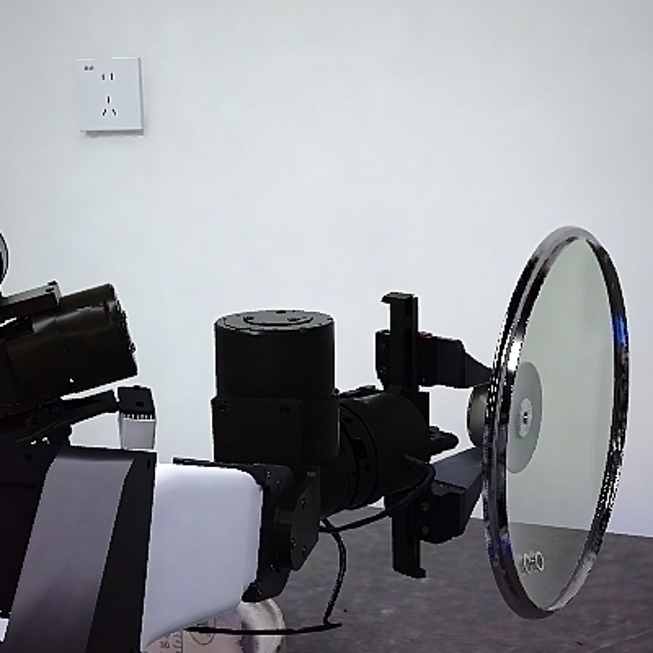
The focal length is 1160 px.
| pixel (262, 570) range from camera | 0.515 metres. |
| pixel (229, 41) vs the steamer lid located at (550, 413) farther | Pixel (229, 41). |
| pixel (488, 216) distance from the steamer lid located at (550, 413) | 0.566 metres. |
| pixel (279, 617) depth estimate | 0.797 metres. |
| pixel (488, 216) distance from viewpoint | 1.284 metres. |
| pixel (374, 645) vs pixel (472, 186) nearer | Pixel (374, 645). |
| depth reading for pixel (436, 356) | 0.670 metres. |
